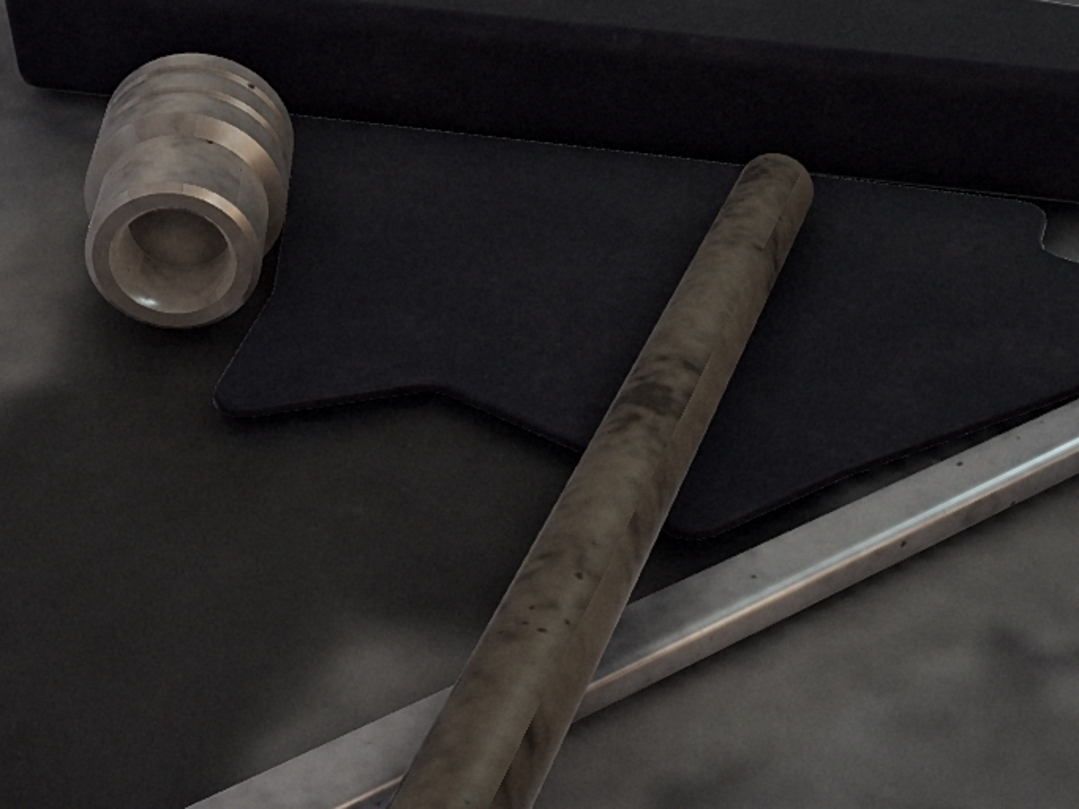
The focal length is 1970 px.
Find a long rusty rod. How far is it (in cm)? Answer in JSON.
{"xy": [621, 482], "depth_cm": 13.6}
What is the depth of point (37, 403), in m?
0.170
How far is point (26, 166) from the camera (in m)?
0.207
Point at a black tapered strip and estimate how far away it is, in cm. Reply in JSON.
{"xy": [1068, 92], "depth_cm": 19.1}
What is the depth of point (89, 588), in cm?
14.9
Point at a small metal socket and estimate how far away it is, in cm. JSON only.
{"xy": [163, 155], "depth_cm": 17.4}
